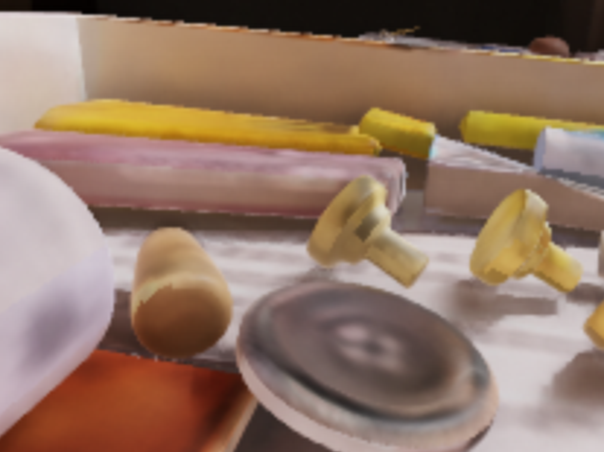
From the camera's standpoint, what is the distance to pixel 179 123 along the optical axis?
14.7 centimetres

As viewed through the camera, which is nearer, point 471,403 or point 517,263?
point 471,403

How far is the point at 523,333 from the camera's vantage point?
9.6 cm

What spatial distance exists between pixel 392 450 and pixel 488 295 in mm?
52

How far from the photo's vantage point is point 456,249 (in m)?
0.12

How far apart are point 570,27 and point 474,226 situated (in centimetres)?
81.2

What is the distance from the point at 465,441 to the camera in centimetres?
6.5

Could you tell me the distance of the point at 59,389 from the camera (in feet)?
0.24

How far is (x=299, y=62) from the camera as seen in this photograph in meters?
0.16

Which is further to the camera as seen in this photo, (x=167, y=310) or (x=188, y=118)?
(x=188, y=118)

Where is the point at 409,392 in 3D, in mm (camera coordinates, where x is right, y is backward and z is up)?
(13, -70, -19)

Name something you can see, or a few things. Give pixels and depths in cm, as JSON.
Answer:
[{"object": "large dark button", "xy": [331, 357], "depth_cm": 7.4}]

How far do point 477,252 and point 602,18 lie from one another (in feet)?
2.08

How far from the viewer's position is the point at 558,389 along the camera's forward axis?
0.08 metres

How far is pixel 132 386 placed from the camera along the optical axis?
0.08 meters

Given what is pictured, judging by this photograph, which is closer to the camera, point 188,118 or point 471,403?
point 471,403

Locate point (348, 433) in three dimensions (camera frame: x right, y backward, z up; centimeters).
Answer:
(0.5, -6.2, -2.0)

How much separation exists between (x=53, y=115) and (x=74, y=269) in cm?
9.7
